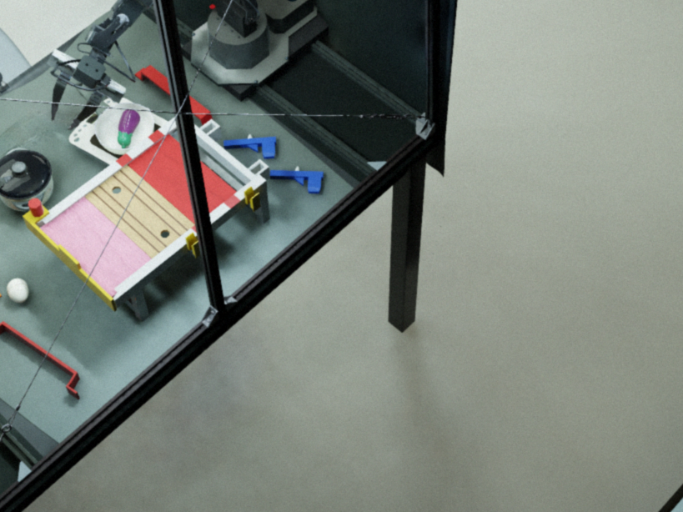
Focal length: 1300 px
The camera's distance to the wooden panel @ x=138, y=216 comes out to 2.40 metres.
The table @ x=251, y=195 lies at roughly 2.41 metres from the camera.
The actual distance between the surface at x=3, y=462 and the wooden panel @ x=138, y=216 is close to 0.50 metres.
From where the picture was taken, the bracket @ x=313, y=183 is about 2.57 metres away.
